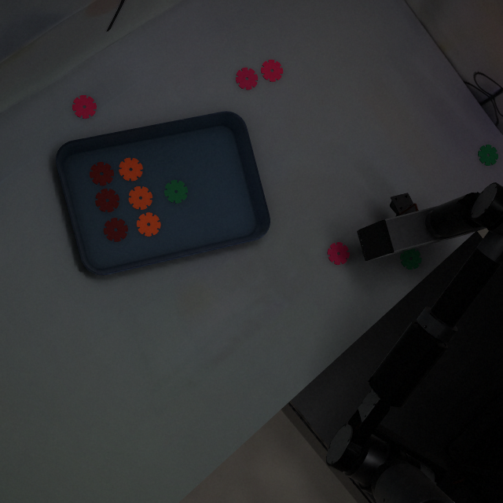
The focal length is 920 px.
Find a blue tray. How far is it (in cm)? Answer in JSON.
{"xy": [222, 170], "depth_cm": 131.2}
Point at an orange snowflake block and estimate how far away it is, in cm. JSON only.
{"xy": [136, 199], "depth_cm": 127.6}
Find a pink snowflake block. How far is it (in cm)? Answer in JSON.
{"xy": [246, 74], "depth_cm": 134.0}
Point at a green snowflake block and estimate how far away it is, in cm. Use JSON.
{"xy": [406, 258], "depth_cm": 136.1}
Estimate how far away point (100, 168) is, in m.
1.270
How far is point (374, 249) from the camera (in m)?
1.203
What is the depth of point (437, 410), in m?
1.730
